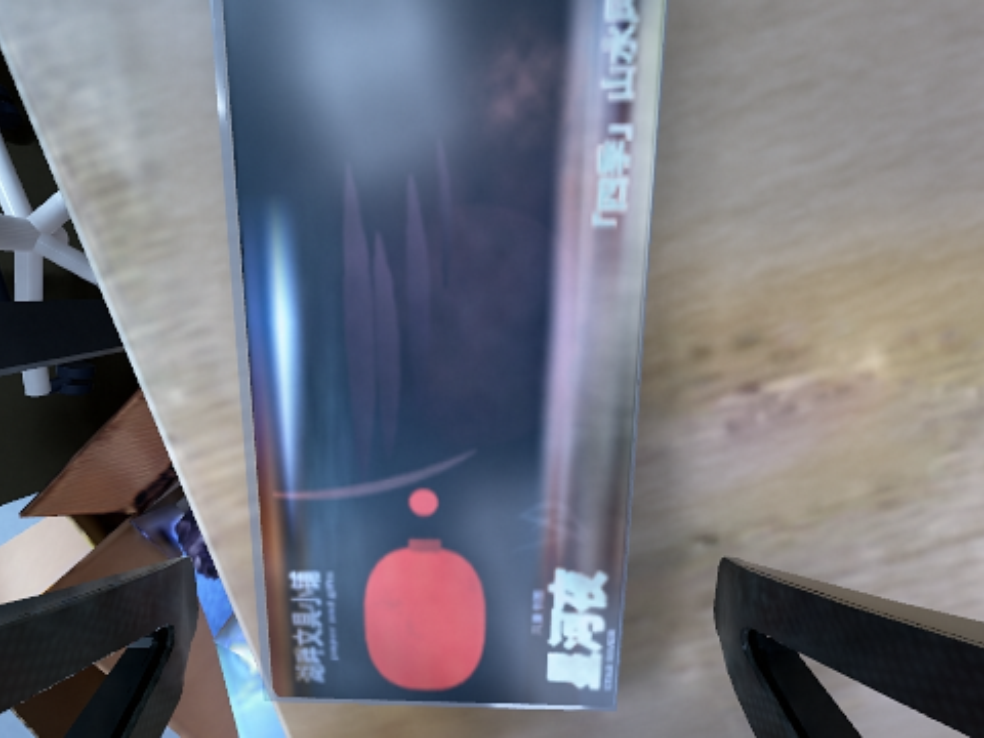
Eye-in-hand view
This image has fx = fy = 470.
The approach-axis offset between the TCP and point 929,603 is 39 millimeters.
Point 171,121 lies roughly 122 millimeters from the fingertips.
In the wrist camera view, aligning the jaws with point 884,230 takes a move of 105 millimeters right and 68 millimeters up.
